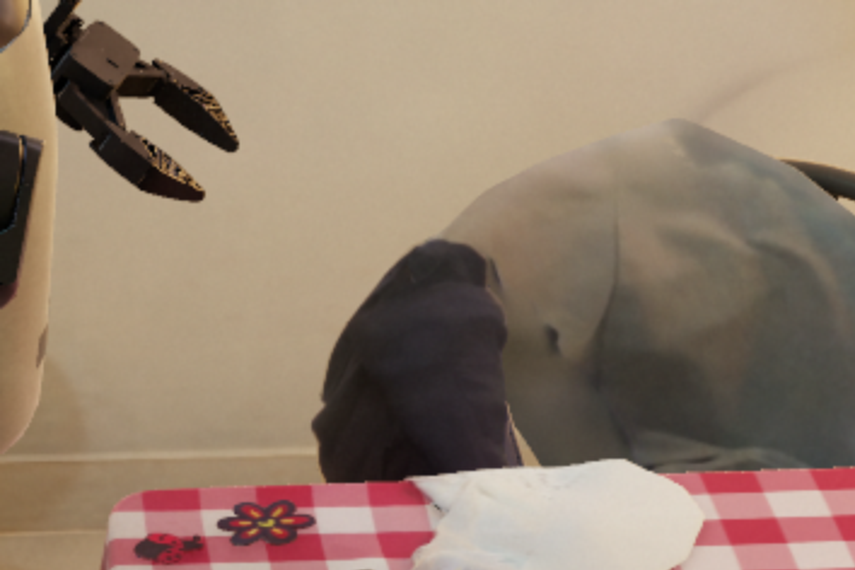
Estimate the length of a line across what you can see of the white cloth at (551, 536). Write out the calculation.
True span ~ 23.2 cm
Opposite edges: (420, 547), (702, 525)
Apparent span = sqrt((702 - 420)**2 + (547 - 525)**2) = 283 px
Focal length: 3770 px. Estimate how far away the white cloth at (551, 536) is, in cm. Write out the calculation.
Distance from the camera = focal length * true span / apparent span = 3770 * 23.2 / 283 = 309.1 cm
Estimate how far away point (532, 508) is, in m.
3.027
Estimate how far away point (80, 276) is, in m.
4.427
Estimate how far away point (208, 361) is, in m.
4.505
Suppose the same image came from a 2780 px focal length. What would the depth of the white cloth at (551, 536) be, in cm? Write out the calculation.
Distance from the camera = focal length * true span / apparent span = 2780 * 23.2 / 283 = 227.9 cm
